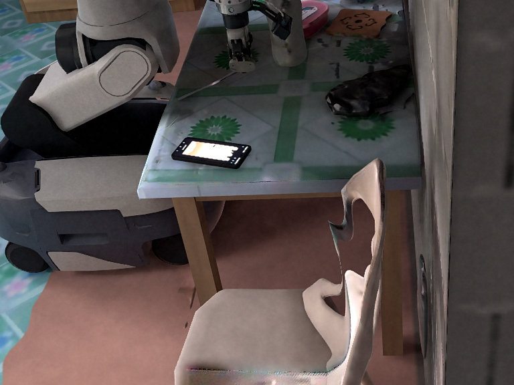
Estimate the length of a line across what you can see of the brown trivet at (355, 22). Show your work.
Actual span ≈ 14.5 cm
Endpoints: (332, 21), (386, 25)
Apparent span = √((386 − 332)² + (25 − 21)²) = 54 px
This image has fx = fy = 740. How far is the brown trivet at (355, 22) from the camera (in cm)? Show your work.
Distance from the camera = focal length × actual span / apparent span = 740 × 14.5 / 54 = 198.7 cm
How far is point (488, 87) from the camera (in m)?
0.80
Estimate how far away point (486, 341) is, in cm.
105.8
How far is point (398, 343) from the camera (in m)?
1.83
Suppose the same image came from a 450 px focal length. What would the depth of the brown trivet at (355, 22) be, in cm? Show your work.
Distance from the camera = focal length × actual span / apparent span = 450 × 14.5 / 54 = 120.8 cm
